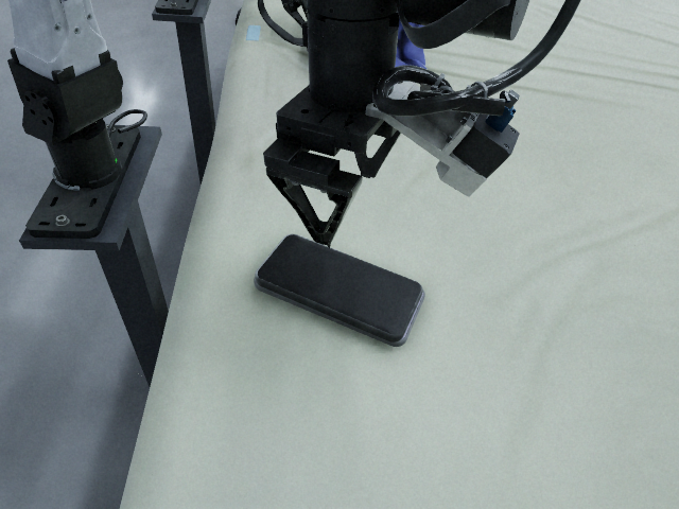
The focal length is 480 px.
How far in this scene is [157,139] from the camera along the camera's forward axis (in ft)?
2.078

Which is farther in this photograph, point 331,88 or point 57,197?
point 57,197

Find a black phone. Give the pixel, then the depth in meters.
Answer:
(386, 291), 0.465 meters

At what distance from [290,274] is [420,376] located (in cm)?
15.7

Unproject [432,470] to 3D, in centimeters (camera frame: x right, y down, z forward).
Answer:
(7.1, 16.6, 36.8)

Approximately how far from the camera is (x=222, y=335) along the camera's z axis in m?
0.437

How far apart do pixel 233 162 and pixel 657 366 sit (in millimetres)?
523

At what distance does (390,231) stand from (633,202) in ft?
1.138

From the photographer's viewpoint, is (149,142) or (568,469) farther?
(149,142)

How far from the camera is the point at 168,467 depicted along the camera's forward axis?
0.355 metres

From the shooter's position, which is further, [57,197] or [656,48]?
[656,48]

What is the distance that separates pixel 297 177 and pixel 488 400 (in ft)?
0.843

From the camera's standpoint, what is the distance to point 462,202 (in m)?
0.605

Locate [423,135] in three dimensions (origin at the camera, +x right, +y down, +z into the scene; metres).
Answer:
(0.054, -0.076, 0.306)

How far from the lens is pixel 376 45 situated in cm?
28.3

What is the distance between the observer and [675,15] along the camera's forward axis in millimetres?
1221

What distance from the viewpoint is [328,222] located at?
354mm

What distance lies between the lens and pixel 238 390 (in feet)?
1.315
